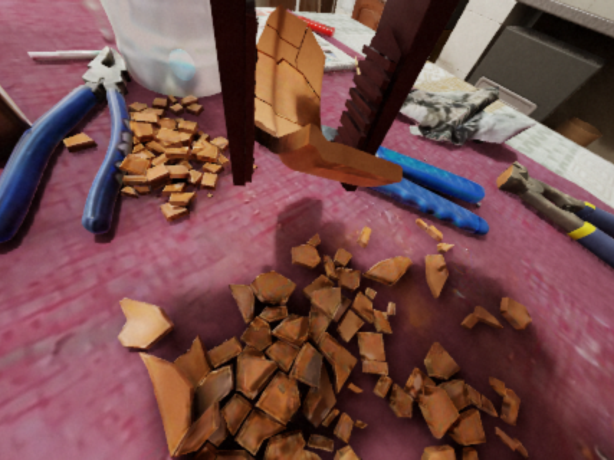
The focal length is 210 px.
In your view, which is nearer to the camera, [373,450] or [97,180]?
[373,450]

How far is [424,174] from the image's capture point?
7.44 inches

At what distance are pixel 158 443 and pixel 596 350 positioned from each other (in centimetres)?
25.6

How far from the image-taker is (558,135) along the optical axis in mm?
348

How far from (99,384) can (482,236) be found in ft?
0.844

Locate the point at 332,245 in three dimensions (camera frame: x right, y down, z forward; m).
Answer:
(0.018, 0.010, 0.148)

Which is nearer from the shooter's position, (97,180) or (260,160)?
(97,180)

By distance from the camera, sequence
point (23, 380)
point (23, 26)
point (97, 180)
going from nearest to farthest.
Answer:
point (23, 380) → point (97, 180) → point (23, 26)

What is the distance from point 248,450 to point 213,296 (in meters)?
0.065

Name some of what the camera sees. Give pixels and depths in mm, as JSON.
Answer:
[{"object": "blue handled pliers", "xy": [19, 166], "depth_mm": 125}, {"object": "patterned rag", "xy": [469, 118], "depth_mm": 271}, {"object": "orange-brown fragment", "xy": [166, 137], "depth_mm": 164}, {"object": "rough terracotta fragment", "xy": [341, 360], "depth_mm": 106}]

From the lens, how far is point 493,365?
0.397 ft

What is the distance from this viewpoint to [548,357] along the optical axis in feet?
0.424

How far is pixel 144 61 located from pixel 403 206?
9.86 inches

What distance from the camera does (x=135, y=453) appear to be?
0.082m

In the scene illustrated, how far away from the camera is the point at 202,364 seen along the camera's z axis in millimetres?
96

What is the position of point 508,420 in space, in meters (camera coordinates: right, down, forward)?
(0.100, 0.095, 0.104)

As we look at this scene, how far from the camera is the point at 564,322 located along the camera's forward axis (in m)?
0.145

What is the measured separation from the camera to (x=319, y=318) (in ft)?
0.377
